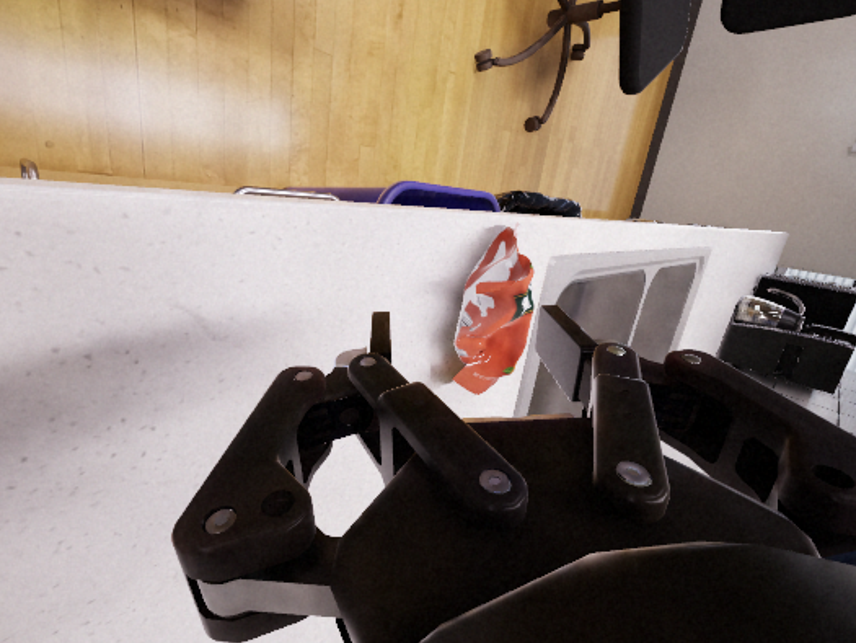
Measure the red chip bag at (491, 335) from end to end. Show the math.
Physical span ~ 14.5 cm
Edge pixels: (480, 394), (512, 228)
Span in pixels = sqrt((512 - 480)**2 + (394 - 228)**2) = 169 px
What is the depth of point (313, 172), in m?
1.171
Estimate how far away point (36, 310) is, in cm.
17.0
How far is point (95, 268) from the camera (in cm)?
18.0
